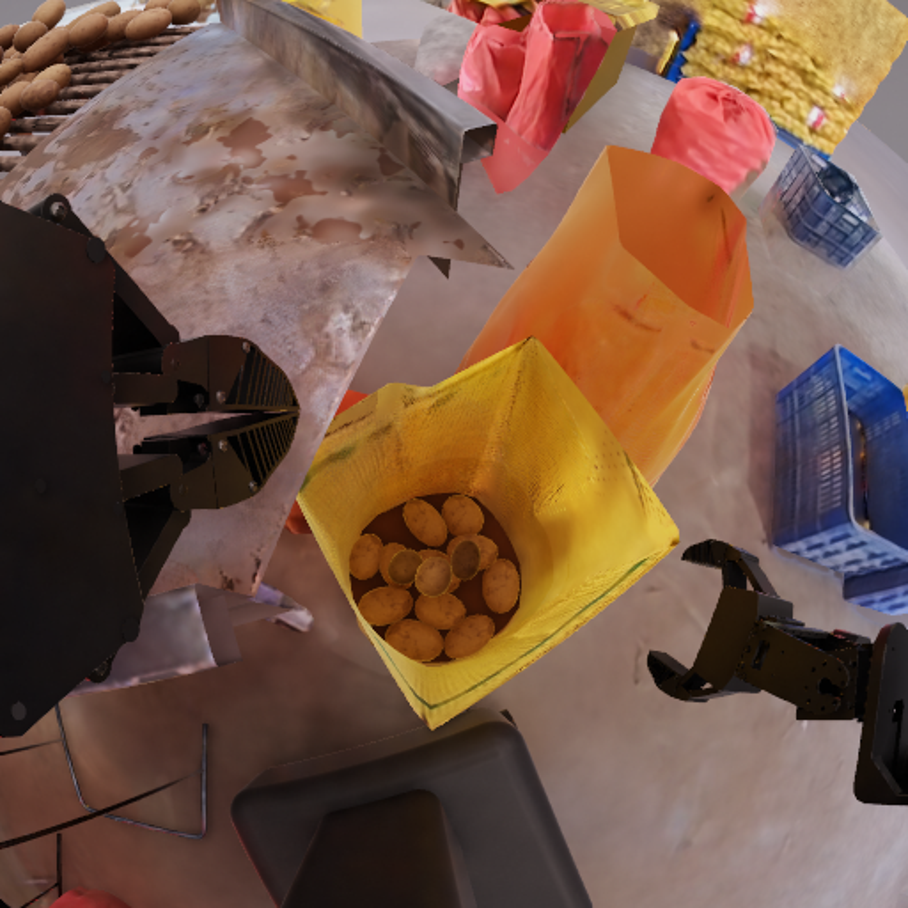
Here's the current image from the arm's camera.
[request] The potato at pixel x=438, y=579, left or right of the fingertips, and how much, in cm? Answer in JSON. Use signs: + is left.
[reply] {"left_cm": -3}
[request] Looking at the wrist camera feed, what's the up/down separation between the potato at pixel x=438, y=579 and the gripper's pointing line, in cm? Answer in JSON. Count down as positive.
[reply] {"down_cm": 18}
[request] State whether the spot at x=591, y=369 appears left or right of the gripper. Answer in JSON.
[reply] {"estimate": "right"}
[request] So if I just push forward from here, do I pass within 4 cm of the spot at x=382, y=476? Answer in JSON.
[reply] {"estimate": false}
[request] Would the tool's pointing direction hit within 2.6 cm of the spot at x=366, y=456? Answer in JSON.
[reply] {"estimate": false}
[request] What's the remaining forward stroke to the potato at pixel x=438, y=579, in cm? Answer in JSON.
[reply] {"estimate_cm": 25}
